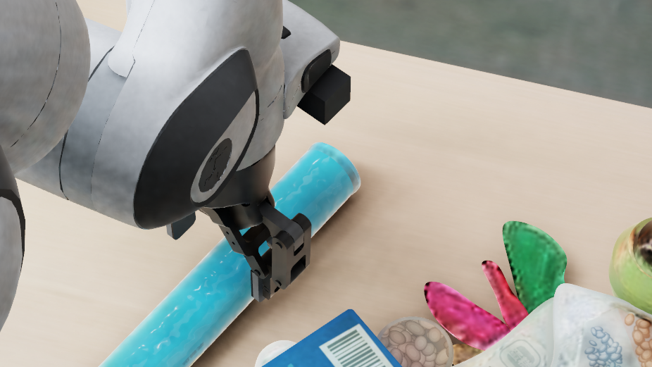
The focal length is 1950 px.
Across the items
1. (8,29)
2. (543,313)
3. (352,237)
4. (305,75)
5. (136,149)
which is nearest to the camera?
(8,29)

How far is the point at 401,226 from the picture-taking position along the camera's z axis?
4.636ft

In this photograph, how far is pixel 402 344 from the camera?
1.328 meters

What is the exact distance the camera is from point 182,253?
139.9 cm

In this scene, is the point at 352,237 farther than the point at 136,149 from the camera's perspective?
Yes

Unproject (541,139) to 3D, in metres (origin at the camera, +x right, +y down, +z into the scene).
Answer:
(0.161, -0.033, 1.456)

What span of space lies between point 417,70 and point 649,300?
312 mm

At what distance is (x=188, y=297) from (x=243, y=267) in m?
0.045

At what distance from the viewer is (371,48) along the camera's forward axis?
59.09 inches

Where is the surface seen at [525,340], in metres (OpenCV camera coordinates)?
(0.133, 0.104, 1.295)

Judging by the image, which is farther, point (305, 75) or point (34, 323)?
point (34, 323)

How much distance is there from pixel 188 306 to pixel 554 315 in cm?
24.8

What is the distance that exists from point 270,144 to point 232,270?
0.197 metres

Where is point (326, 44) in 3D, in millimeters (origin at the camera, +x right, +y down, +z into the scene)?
(0, -85, 1183)

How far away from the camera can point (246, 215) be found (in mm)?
1221

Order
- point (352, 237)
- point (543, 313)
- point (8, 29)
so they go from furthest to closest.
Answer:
point (352, 237) → point (543, 313) → point (8, 29)

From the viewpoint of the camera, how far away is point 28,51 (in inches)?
30.11

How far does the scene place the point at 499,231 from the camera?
1411 mm

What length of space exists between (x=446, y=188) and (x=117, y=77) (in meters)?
0.461

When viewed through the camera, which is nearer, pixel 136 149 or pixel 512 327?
pixel 136 149

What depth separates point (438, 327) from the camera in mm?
1335

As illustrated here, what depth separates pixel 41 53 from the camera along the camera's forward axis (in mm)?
776

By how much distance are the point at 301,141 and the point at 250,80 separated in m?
0.404
